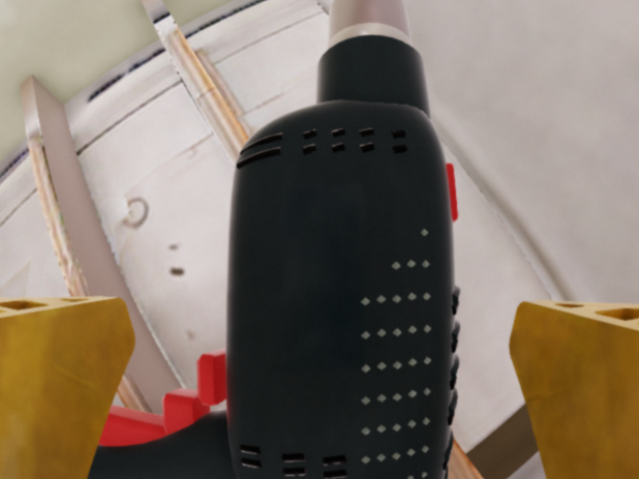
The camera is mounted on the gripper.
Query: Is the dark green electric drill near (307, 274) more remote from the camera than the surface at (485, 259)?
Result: no
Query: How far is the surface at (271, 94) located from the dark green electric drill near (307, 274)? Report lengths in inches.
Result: 6.4 in
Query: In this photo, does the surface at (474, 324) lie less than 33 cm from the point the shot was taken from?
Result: yes
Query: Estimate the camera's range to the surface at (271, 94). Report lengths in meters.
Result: 0.217 m
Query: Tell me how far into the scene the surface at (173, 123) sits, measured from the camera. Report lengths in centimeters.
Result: 21.4 cm
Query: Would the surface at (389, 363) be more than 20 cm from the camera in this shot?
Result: no
